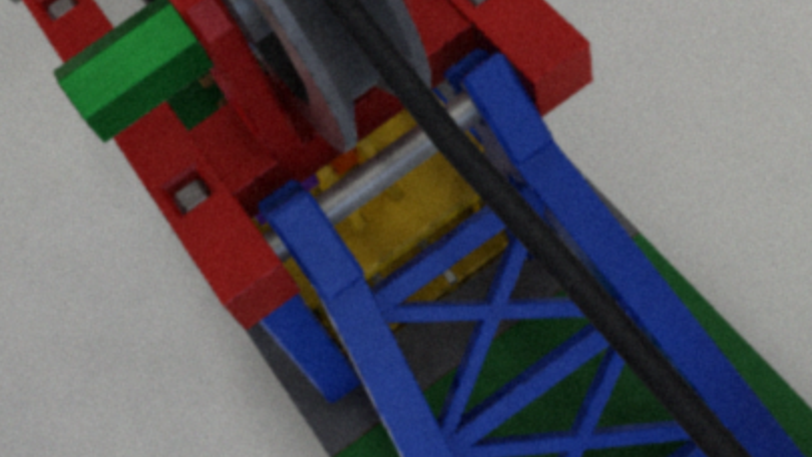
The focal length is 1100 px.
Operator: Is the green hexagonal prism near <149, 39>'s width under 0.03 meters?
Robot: Yes.
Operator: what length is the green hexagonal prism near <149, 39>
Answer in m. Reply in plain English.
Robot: Roughly 0.024 meters.
